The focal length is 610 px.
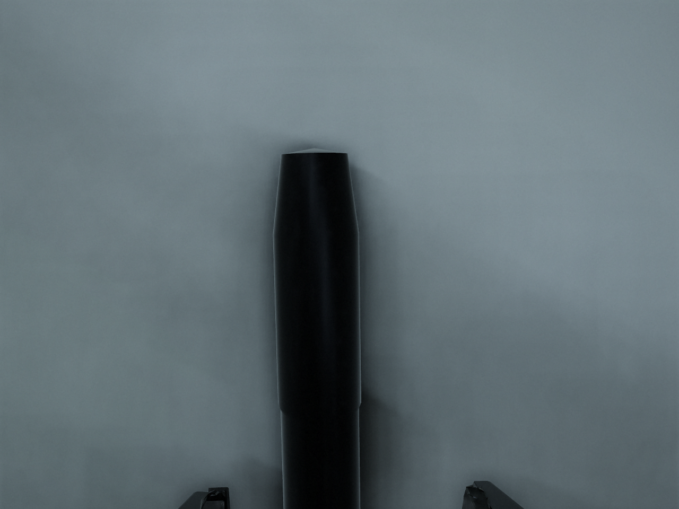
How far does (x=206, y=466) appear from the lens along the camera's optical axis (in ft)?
0.36

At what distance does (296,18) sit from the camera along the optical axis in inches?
3.96

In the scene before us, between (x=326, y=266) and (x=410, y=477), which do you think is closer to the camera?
(x=326, y=266)

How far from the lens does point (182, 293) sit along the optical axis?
10.6 centimetres

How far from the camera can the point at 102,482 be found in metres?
0.11

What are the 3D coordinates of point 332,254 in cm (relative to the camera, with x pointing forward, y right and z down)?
(9.0, -0.1, 0.0)

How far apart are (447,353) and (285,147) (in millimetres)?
46

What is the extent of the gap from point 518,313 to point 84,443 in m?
0.08

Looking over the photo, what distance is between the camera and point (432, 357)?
0.354ft

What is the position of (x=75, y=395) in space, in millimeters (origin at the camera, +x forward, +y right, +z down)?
(107, -47, 25)

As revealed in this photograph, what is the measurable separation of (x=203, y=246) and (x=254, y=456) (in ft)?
0.13

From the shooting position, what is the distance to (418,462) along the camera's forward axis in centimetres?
11.0

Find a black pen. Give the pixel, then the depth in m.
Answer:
(310, 375), 0.092 m

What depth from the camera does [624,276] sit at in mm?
107

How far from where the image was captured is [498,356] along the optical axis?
10.8cm

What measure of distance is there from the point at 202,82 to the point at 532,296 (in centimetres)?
6.8
